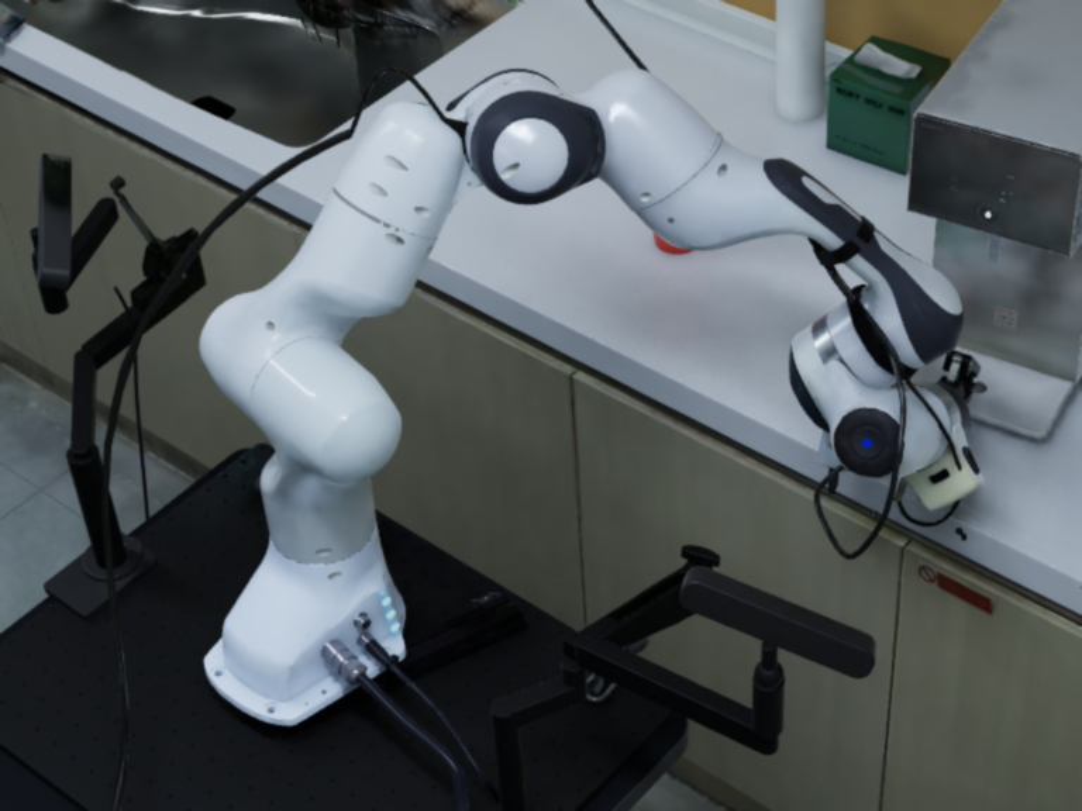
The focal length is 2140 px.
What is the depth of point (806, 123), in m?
2.796
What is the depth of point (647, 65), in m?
2.917
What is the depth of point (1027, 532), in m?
2.232
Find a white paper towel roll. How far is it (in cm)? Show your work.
Position in the image: (796, 44)
Endpoints: (776, 61), (825, 61)
Size in pixels = 825 − 776 = 49 px
Real size ≈ 6.2 cm
Distance = focal length × real size ÷ size in pixels = 2140 × 6.2 ÷ 49 = 270.8 cm
